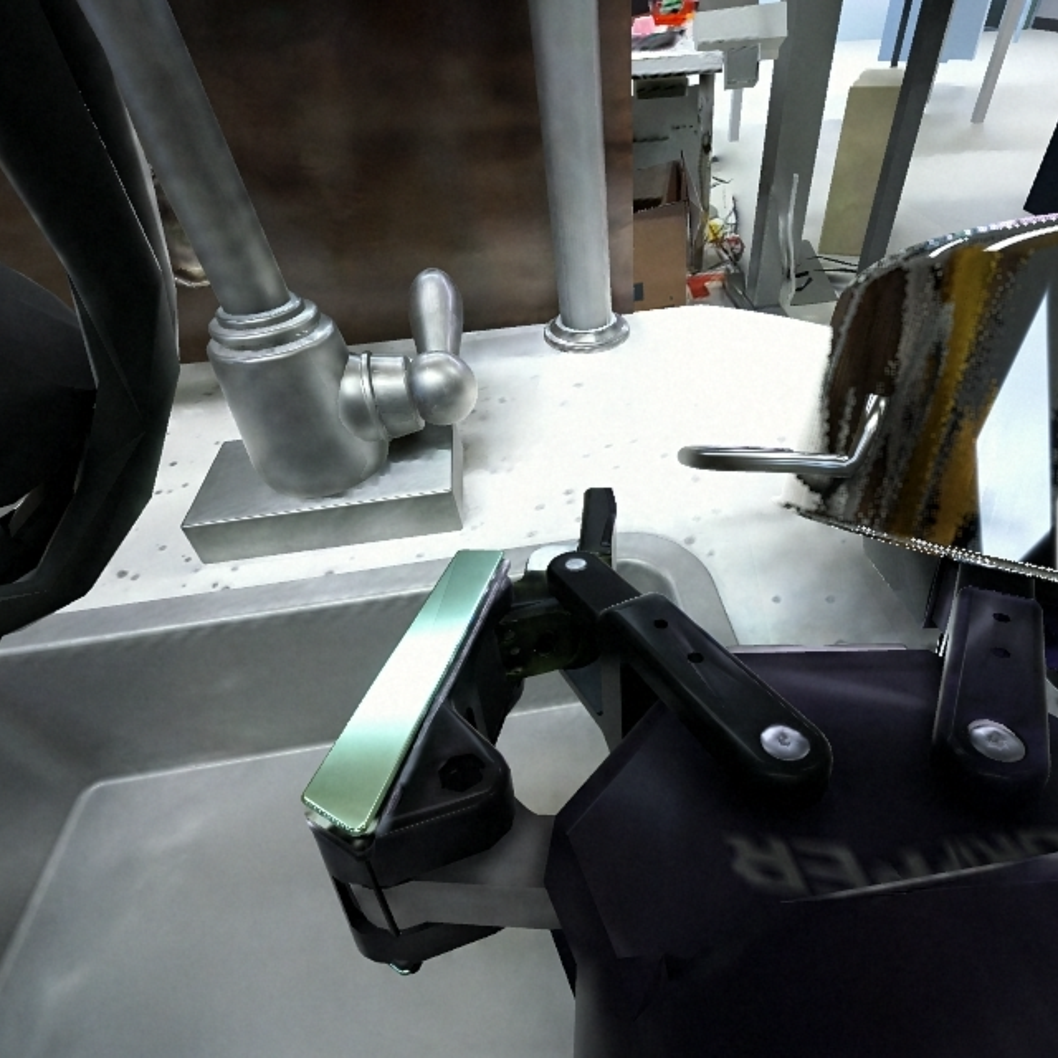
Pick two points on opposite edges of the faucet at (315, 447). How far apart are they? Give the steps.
Actual size ≈ 8.3 cm
Opposite edges: (296, 294), (329, 548)
Size in pixels = √((329 - 296)² + (548 - 294)²) = 256 px
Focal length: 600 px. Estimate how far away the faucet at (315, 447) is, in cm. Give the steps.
Distance from the camera = focal length · actual size / size in pixels = 600 · 8.3 / 256 = 19.5 cm
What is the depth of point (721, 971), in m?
0.045
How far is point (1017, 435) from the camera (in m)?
0.098
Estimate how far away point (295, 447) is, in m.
0.189
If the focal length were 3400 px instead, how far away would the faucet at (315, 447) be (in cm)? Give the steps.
Distance from the camera = focal length · actual size / size in pixels = 3400 · 8.3 / 256 = 110.2 cm
